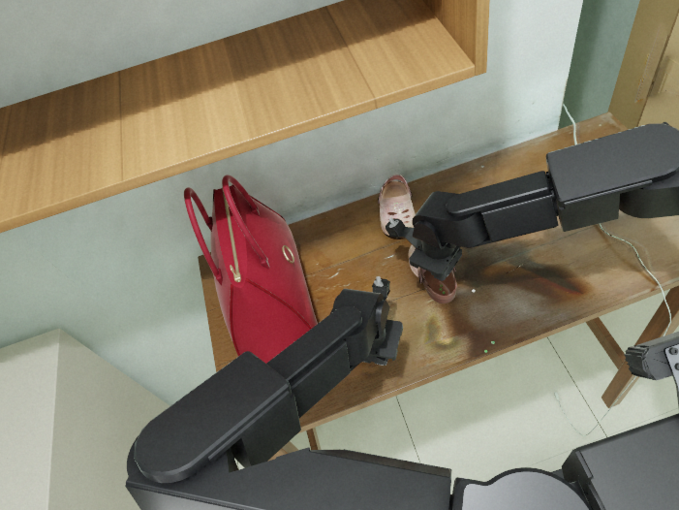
Which is farther away in this picture, pixel column 316, row 192 or the red handbag at column 239, row 239?
pixel column 316, row 192
What is the true 3D distance from the red handbag at column 239, row 239 to pixel column 264, row 312? (Unit: meters) Just the number.
0.125
Distance of pixel column 218, row 468 from camera < 0.28 m? (Y/N)
N
What's farther from the viewpoint: pixel column 264, row 312 or pixel column 244, row 396?
pixel column 264, row 312
